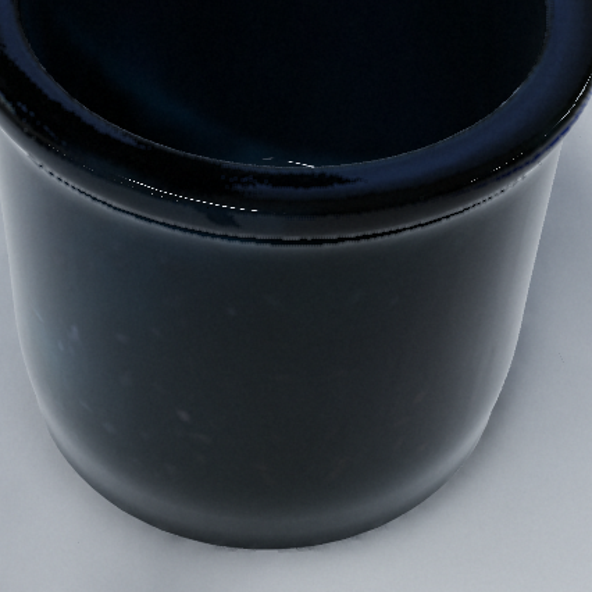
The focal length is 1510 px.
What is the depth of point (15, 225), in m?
0.244
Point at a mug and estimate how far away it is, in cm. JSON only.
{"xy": [303, 267], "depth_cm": 21.8}
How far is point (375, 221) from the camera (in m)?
0.210
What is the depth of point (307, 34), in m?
0.303
